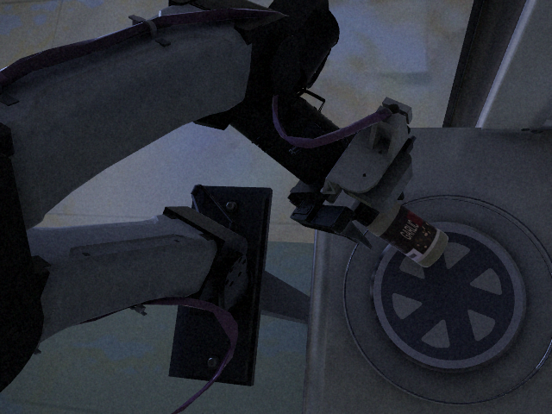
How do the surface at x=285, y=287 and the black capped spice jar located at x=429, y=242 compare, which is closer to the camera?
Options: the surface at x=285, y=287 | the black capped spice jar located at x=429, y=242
the black capped spice jar located at x=429, y=242
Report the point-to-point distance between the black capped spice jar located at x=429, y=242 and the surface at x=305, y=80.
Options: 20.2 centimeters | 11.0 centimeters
20.2 centimeters
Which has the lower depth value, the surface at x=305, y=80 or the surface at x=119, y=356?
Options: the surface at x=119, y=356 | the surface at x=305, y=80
the surface at x=305, y=80
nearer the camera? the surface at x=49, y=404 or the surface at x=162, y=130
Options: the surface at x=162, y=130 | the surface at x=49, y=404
the surface at x=162, y=130
